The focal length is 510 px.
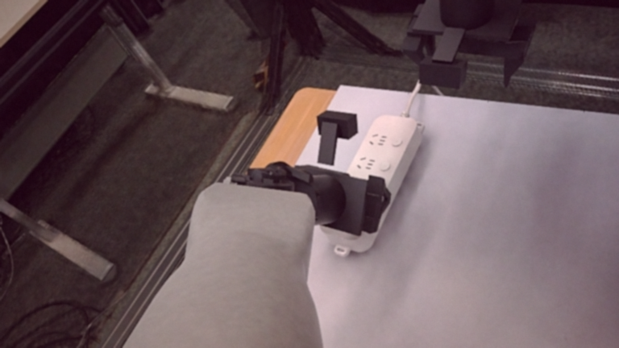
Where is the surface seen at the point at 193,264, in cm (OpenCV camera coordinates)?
(-6.5, 5.0, 28.1)

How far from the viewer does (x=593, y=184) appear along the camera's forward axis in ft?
1.991

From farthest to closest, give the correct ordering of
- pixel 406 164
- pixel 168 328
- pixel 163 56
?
pixel 163 56 → pixel 406 164 → pixel 168 328

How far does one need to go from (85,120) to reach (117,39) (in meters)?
0.489

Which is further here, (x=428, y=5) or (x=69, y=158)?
(x=69, y=158)

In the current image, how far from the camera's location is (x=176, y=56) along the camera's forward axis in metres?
2.350

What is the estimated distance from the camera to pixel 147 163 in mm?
1963

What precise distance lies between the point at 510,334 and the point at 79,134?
2143 millimetres

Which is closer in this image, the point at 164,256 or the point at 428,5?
the point at 428,5

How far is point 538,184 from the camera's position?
0.631 meters

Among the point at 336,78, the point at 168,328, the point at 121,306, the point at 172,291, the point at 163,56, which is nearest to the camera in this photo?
the point at 168,328

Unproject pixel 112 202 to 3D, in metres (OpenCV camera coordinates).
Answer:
(-0.742, 0.108, 1.902)

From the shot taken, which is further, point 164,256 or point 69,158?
point 69,158

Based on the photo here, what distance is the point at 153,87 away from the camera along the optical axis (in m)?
2.215

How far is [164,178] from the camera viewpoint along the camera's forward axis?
73.95 inches

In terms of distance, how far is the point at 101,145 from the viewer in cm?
214.6

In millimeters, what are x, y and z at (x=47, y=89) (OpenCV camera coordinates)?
(-941, -306, 1818)

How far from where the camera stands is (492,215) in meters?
0.629

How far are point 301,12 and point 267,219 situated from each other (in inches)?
63.02

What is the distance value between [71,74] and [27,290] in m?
0.795

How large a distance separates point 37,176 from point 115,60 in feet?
2.073

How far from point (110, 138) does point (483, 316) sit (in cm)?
192.6

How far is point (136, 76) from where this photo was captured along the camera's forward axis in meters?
2.371
